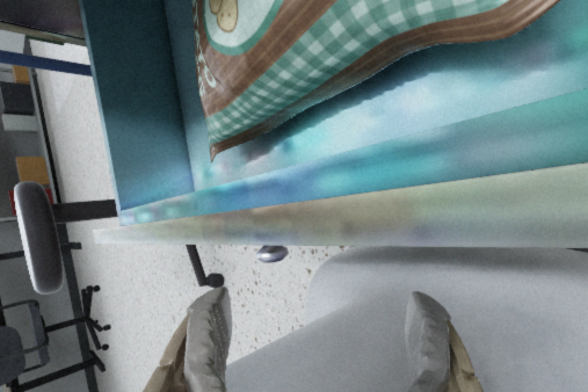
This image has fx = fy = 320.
<question>sideways offset the surface at (498,339) vs gripper
Tell me briefly.</question>
<answer>14.7 centimetres right to line up with the surface at (498,339).</answer>
<question>Sideways move to line up with the surface at (202,55), please. Answer in a sentence.</question>
<answer>It's 9.3 centimetres left.</answer>
<question>The surface at (224,169): how far in front of the fingers, along the direction the hand points? Tell me briefly.</question>
<answer>Estimated 25.8 centimetres.</answer>
<question>Tell me whether the jaws would still fall short of the surface at (498,339) once pushed 3 centimetres along their axis. (yes/no)</question>
<answer>yes</answer>
<question>Quick one: depth of the surface at (202,55)? Tell me briefly.</question>
<answer>Roughly 24.7 centimetres from the viewpoint.</answer>
